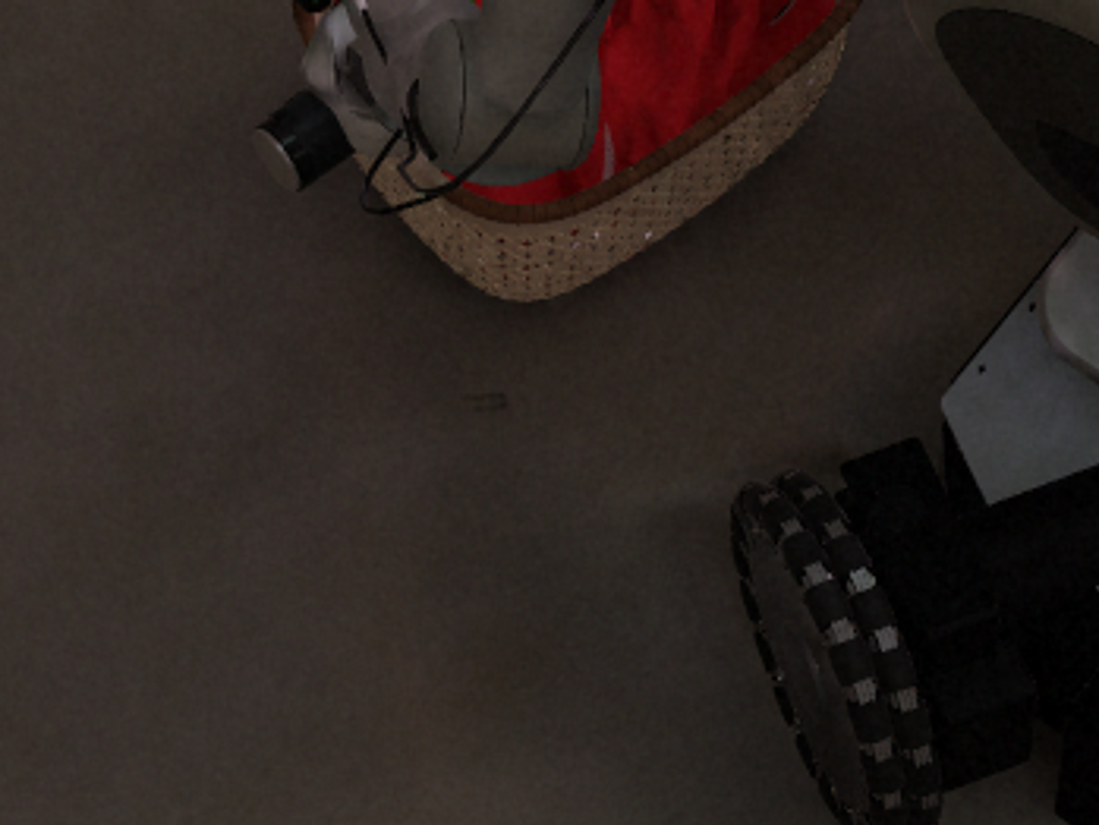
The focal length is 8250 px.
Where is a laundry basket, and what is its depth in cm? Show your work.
Position in the image: (606, 203)
Edge pixels: (451, 267), (827, 85)
Apparent size = √((827 − 451)² + (267 − 85)²) = 418 px
True size ≈ 23.0 cm
Distance = focal length × true size ÷ apparent size = 8250 × 23.0 ÷ 418 = 453.9 cm
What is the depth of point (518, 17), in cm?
400.8
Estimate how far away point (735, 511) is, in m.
4.34
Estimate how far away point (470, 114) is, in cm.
405.0
